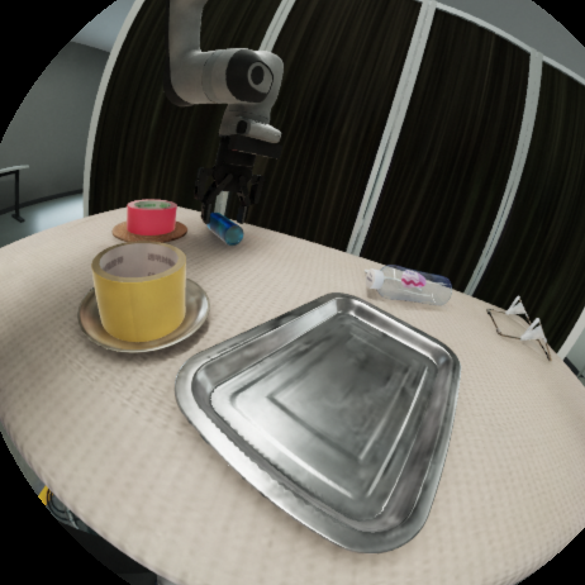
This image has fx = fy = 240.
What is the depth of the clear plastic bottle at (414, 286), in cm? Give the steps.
Actual span ~ 5.2 cm
Endpoints: (412, 301), (418, 271)
Apparent span = sqrt((418 - 412)**2 + (301 - 271)**2) = 31 px
Depth = focal length * actual span / apparent span = 240 * 5.2 / 31 = 40.3 cm
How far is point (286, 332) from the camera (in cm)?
22.8
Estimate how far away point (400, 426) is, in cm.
16.8
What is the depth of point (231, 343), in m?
0.180
